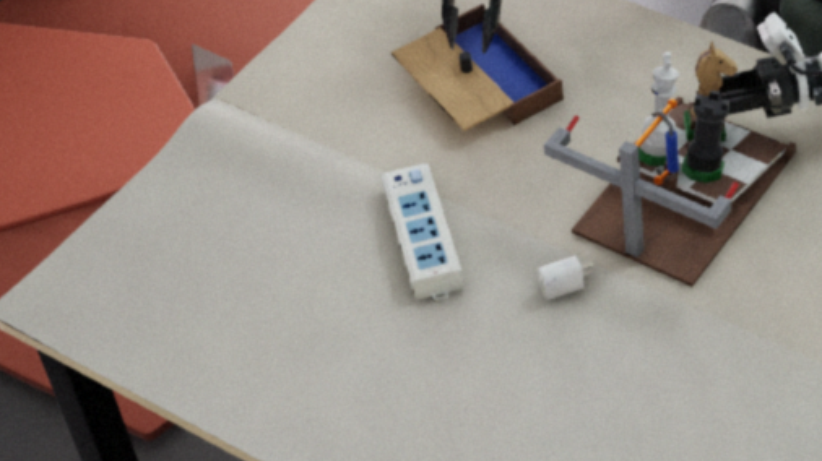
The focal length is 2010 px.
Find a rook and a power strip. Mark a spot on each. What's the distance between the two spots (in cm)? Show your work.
Rook: at (709, 156), depth ≈ 225.3 cm
Power strip: at (419, 239), depth ≈ 225.4 cm
Difference across the image ≈ 33.8 cm
Depth difference = 225.4 − 225.3 = 0.1 cm
Distance = √(difference across the image² + depth difference²) = √(33.8² + 0.1²) = 33.8 cm
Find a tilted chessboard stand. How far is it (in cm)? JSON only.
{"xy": [650, 223], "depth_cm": 228.2}
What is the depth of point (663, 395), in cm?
212.1
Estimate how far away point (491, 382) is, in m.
2.150
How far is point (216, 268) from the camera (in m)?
2.291
